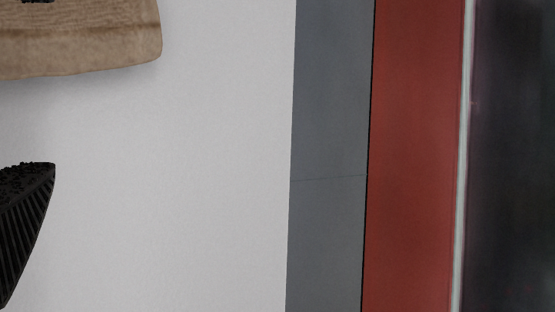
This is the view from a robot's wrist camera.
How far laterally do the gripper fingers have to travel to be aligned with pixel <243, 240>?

Right: 1.7 inches.

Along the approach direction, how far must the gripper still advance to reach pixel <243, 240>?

5.9 inches.

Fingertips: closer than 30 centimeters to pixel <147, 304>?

Yes.

